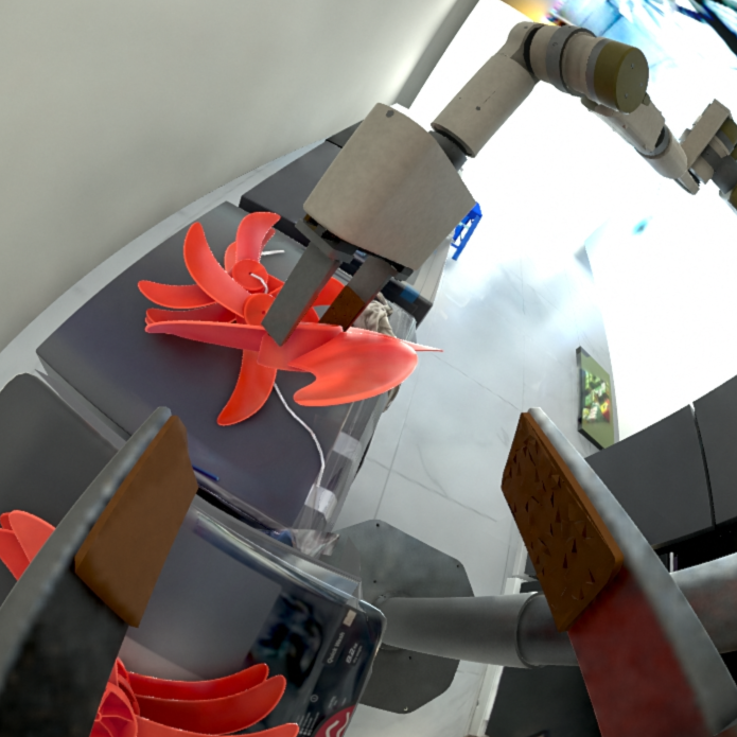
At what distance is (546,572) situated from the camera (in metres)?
0.07

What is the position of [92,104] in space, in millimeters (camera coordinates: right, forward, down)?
(-980, 834, -973)

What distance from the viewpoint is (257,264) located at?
61.3 cm

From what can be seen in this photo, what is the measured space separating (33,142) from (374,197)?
1386 mm

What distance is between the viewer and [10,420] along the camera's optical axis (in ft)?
0.93

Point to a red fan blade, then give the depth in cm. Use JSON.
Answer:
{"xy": [343, 381], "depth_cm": 15.5}

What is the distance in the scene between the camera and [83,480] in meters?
0.31

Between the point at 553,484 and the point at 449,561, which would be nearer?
the point at 553,484

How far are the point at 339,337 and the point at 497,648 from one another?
0.63m

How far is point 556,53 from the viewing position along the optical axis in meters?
0.16

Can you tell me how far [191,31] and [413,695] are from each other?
2564 millimetres

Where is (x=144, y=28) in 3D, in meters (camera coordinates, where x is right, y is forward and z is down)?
(-0.787, 0.757, -1.248)

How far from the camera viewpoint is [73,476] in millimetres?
305

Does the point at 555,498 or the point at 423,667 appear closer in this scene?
the point at 555,498

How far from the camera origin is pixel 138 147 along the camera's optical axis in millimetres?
1232

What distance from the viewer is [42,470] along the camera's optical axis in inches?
11.24

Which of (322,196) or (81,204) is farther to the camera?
(81,204)

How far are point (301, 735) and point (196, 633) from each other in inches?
7.49
